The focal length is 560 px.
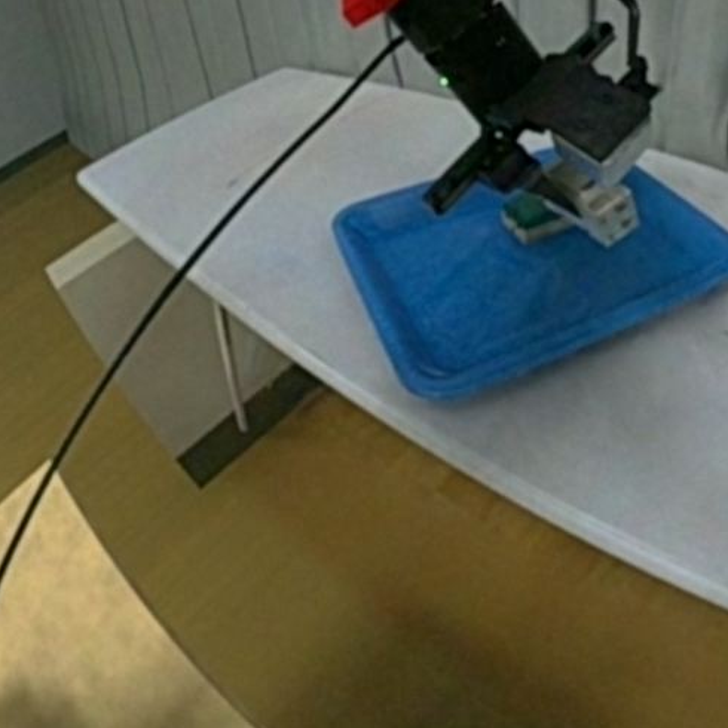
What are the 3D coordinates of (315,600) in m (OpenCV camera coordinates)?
(-0.110, 0.459, 1.027)

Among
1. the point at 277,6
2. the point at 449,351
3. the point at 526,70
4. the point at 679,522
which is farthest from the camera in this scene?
the point at 277,6

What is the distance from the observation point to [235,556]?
1122 mm

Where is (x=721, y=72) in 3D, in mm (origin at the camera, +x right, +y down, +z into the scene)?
(367, -300, 437)

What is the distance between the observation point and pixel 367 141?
68.5 cm

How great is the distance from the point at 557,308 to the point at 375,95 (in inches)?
21.54

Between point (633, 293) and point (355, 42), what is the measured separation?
67.1 centimetres

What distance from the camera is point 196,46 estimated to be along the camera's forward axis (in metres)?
1.230

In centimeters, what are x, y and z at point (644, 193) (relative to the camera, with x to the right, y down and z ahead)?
(27.1, -16.2, 47.5)

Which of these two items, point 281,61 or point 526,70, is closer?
point 526,70

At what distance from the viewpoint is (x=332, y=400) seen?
135.1 centimetres

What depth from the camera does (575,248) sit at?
463 millimetres

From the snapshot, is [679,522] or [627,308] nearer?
[679,522]

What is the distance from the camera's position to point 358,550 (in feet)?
3.547

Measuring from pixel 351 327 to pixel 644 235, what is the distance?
279 mm

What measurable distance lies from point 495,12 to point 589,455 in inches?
10.72

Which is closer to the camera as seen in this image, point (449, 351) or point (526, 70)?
point (526, 70)

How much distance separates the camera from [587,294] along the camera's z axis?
1.386ft

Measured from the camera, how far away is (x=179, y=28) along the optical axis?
1.242 m

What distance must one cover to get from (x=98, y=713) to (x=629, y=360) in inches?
17.64

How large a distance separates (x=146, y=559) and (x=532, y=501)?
1.073m

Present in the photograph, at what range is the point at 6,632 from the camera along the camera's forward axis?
1.124 ft

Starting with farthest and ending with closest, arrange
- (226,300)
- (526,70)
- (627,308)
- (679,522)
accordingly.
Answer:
(226,300) → (627,308) → (679,522) → (526,70)
